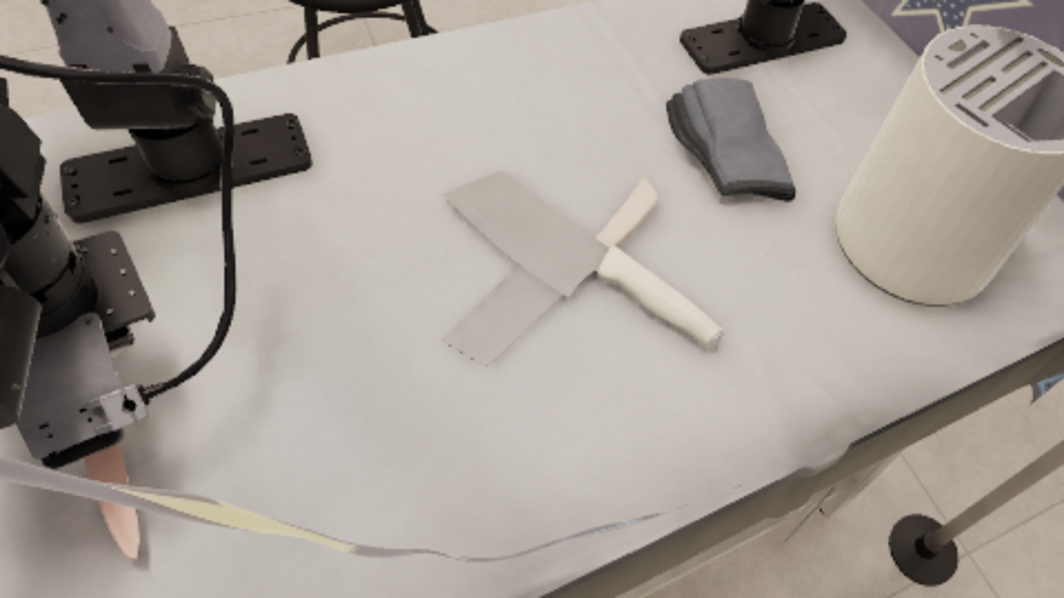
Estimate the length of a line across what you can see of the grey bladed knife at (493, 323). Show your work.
Actual span ≈ 9.2 cm
Edges: (463, 353), (540, 280)
Span in the image = √((540 - 463)² + (353 - 280)²) = 106 px
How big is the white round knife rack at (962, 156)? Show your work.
Actual span ≈ 24.5 cm
Edges: (871, 281), (1048, 44)
Span in the image = √((1048 - 871)² + (281 - 44)²) = 296 px
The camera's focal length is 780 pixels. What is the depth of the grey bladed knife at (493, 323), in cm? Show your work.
Depth = focal length × actual span / span in the image = 780 × 9.2 / 106 = 67.7 cm
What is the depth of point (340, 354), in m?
0.620
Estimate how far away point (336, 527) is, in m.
0.543
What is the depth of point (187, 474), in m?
0.552
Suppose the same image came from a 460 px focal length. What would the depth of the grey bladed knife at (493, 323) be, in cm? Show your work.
Depth = focal length × actual span / span in the image = 460 × 9.2 / 106 = 39.9 cm
